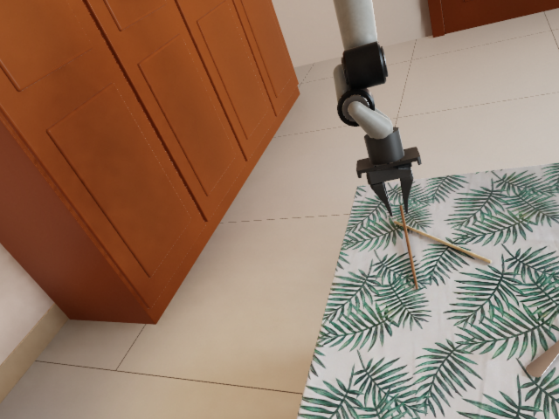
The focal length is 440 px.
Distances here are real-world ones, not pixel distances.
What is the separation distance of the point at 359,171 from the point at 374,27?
0.735 feet

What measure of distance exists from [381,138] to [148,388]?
118.6 centimetres

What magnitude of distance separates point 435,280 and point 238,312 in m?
0.989

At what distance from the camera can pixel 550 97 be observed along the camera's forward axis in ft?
6.612

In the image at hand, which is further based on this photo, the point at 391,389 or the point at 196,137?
the point at 196,137

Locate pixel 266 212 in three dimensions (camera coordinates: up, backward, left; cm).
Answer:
(-1.4, -204.9, 5.9)

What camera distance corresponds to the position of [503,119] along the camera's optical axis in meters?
2.003

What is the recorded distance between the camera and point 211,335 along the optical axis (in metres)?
1.544

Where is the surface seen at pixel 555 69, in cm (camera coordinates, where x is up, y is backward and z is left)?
(70.1, -219.9, -138.2)

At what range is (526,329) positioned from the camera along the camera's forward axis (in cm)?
60.5

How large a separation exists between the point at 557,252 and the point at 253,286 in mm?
1142

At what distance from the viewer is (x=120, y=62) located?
5.232ft

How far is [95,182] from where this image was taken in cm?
144.3

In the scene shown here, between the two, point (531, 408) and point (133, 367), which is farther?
point (133, 367)

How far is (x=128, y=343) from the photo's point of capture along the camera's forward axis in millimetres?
1656

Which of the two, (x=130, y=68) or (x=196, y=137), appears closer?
(x=130, y=68)

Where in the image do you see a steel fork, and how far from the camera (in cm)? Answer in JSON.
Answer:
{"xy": [534, 367], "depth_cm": 55.7}

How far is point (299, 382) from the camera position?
1.277 metres
